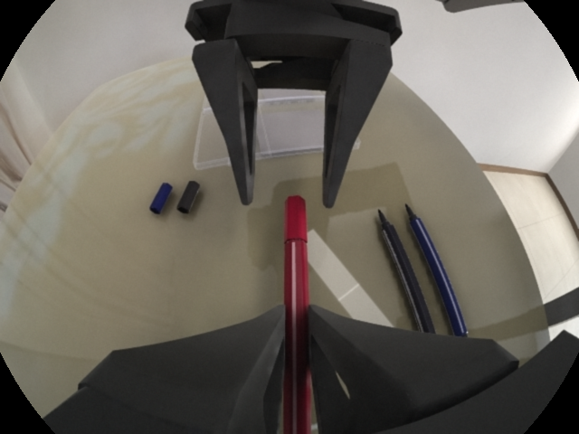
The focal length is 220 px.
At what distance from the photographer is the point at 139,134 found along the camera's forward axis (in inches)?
8.96

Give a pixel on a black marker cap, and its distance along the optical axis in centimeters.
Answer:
(186, 198), 15.6 centimeters

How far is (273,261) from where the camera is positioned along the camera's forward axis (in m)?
0.143

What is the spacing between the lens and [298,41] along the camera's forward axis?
0.231 feet

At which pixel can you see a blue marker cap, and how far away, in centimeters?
[164,196], 16.0 centimeters

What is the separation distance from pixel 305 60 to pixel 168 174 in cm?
15.6

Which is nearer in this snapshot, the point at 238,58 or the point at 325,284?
the point at 238,58

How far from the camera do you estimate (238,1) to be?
6.0 cm

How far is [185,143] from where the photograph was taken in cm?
21.1

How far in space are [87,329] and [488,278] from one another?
333 mm

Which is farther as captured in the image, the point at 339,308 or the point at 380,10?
the point at 339,308

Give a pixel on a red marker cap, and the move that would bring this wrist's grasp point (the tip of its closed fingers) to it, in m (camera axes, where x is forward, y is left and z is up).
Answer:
(293, 230), offset (0.017, 0.001, 0.037)

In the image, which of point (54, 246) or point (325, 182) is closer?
point (325, 182)

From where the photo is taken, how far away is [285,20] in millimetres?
65

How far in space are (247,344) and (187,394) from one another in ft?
0.060

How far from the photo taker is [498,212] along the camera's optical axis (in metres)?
0.172

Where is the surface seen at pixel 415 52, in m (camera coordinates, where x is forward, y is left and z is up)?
(0.656, -0.549, 0.714)

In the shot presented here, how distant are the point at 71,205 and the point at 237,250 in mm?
220

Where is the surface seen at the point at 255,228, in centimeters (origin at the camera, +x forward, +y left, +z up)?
(15.6, 2.4, -0.8)

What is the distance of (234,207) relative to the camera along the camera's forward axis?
0.166 metres
